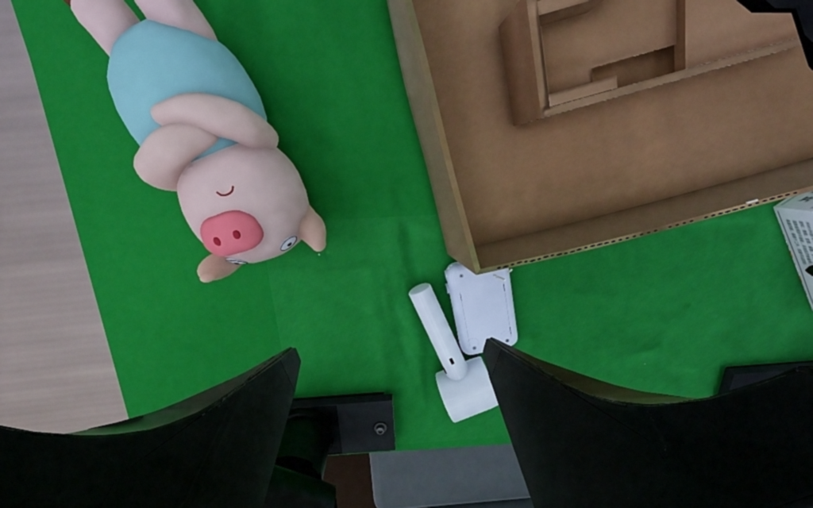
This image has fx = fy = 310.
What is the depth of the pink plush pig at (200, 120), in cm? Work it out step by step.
Actual size ≈ 9.3 cm
Edges: (135, 154), (257, 92)
Size in pixels = √((257 − 135)² + (154 − 92)²) = 137 px
Distance = focal length × actual size ÷ size in pixels = 310 × 9.3 ÷ 137 = 21.0 cm
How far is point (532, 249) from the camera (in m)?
0.274
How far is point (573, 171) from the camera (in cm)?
30.4
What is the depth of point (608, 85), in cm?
23.1
